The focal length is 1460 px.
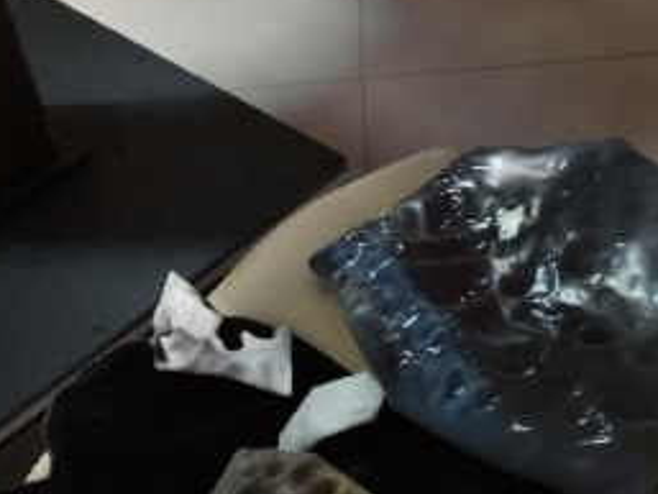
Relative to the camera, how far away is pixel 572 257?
93.1 centimetres

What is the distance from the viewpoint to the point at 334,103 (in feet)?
6.033

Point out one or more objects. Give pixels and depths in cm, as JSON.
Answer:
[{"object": "dark plastic bag", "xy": [641, 318], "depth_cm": 88.9}, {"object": "crumpled white wrapper", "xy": [183, 300], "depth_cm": 96.5}]

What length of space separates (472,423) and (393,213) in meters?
0.192

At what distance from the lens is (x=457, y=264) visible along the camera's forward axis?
3.030 feet

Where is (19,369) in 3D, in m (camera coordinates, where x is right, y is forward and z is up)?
(-0.241, 1.221, -0.097)

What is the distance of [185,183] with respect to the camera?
1.363 meters

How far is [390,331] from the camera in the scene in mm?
877

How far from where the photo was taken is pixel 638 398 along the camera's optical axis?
2.747 feet

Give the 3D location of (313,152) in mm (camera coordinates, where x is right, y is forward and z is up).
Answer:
(-13, 1373, 88)

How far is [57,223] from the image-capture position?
4.405 feet

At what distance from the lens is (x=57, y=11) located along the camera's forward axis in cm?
158.5
